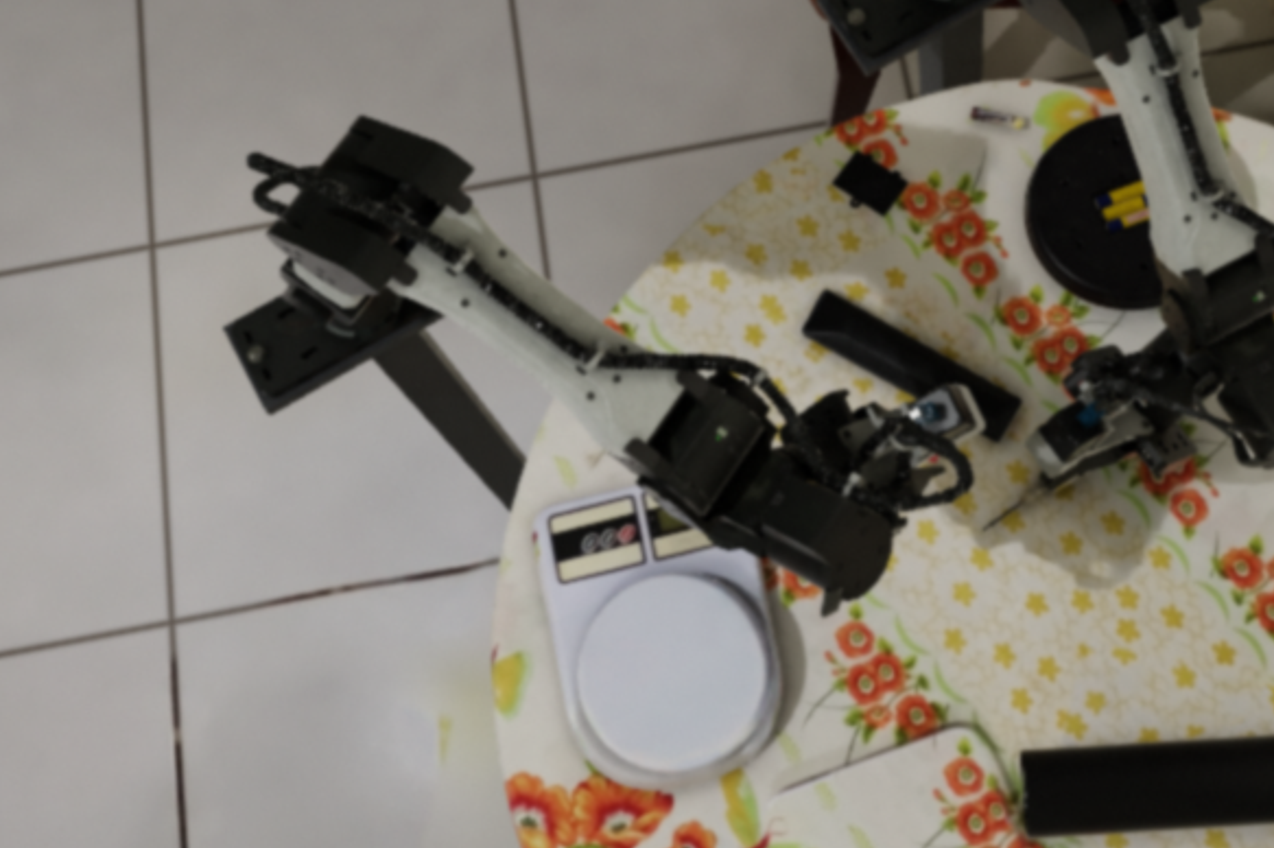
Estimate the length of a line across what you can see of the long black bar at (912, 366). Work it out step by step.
Real span ≈ 17.7 cm
Edges: (812, 310), (1011, 422)
Span in the image = √((1011 − 812)² + (422 − 310)²) = 228 px
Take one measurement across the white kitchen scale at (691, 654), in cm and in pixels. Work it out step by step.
Real span ≈ 15.6 cm
Edges: (557, 656), (768, 614)
Span in the image = √((768 − 557)² + (656 − 614)²) = 215 px
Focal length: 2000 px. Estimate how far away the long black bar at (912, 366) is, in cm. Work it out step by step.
Depth = focal length × real span ÷ span in the image = 2000 × 17.7 ÷ 228 = 155.3 cm
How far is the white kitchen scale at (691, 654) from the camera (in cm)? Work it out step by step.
Depth = focal length × real span ÷ span in the image = 2000 × 15.6 ÷ 215 = 145.1 cm
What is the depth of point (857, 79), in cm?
207.9
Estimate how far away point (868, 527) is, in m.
1.217
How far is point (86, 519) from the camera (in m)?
2.230
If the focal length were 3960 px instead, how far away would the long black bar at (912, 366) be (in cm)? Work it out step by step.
Depth = focal length × real span ÷ span in the image = 3960 × 17.7 ÷ 228 = 307.4 cm
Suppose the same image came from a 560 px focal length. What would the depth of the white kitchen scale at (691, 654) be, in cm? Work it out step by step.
Depth = focal length × real span ÷ span in the image = 560 × 15.6 ÷ 215 = 40.6 cm
